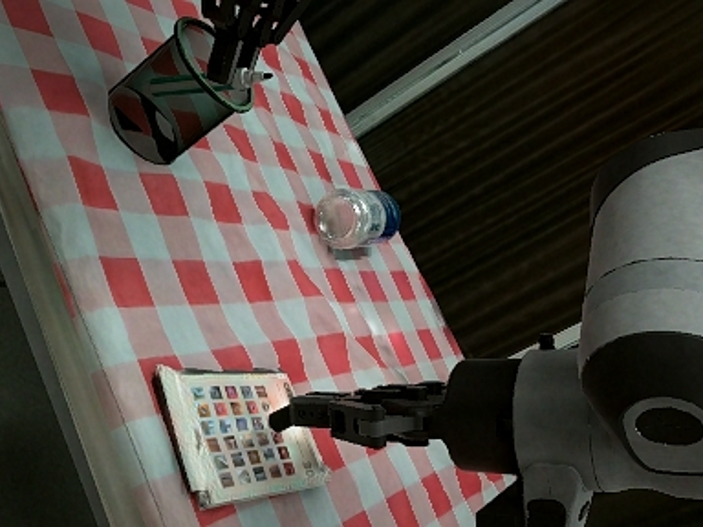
Along the viewing direction, how far away is the point at column 550, row 483 in m?
=> 0.503m
How far is the point at column 293, row 132 from the white card box at column 205, row 441 in m?
=> 0.490m
When you look at this photo, can you tell me which of the two, the point at column 401, row 483 or the dark cylindrical container at column 178, row 103, is positioned farther away from the camera that took it?
=> The point at column 401, row 483
I'm wondering how far the point at column 550, row 483 is from the point at column 504, row 478. Measure in m.
=> 0.531m
Does the gap between the lens and the white card box at column 205, row 441 exceed 1.2m?
=> No
As seen in the photo, which lies farther from the camera: the point at column 451, row 408 or the point at column 253, row 255?
=> The point at column 253, row 255
